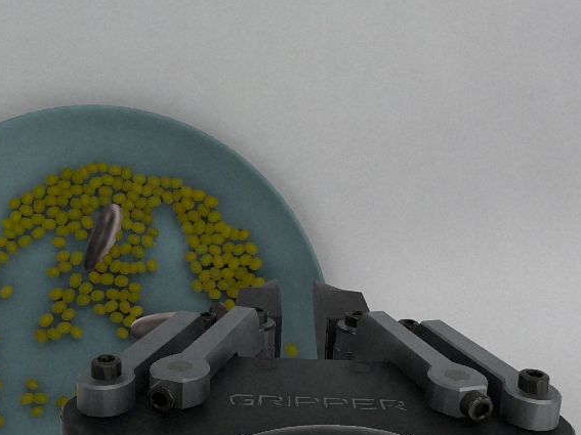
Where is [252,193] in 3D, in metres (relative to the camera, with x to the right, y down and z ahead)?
(-0.015, -0.009, 0.253)

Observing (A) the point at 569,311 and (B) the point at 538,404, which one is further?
(A) the point at 569,311

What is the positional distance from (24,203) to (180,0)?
0.10m

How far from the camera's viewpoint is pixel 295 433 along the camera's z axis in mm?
90

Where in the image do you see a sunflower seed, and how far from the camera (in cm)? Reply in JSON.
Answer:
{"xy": [107, 215], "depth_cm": 26.0}

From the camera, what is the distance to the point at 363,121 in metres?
0.28

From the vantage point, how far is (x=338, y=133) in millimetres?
274

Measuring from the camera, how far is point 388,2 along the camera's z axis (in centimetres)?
27.7

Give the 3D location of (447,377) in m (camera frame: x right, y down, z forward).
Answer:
(0.029, 0.030, 0.122)

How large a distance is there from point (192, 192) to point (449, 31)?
127 millimetres

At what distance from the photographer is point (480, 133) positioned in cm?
27.5

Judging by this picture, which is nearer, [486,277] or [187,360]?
[187,360]

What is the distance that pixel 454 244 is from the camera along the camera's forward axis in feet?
0.90

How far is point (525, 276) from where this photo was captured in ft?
0.90

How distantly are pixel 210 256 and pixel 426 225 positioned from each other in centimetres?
9.0

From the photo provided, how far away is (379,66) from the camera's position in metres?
0.28

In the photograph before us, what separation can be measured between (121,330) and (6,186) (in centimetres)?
7.3
